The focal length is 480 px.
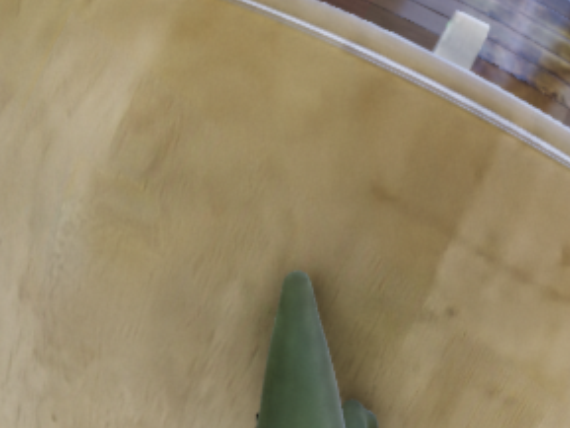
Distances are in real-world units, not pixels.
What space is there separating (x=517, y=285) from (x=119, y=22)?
0.18 meters

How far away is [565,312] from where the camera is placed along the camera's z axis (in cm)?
14.9

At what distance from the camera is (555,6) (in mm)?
1010

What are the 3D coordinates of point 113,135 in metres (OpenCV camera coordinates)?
(-0.065, -0.030, 0.171)

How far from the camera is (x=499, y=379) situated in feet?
0.50

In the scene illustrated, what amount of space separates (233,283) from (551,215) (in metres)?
0.12

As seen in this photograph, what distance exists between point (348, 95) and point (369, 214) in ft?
0.14

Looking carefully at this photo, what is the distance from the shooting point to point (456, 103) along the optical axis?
156mm

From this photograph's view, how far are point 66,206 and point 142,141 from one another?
40mm

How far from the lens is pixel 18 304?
0.576 feet

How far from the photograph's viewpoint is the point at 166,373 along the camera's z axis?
16.7cm

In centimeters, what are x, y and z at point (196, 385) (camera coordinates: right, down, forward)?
(-3.3, 6.2, 16.5)

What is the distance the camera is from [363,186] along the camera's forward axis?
159mm

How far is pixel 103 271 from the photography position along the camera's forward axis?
0.559 feet

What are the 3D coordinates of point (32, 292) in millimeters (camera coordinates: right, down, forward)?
(-103, 30, 175)

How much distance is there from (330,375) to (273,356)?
1.7 cm

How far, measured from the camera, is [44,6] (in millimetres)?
177

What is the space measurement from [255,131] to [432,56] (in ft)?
0.23
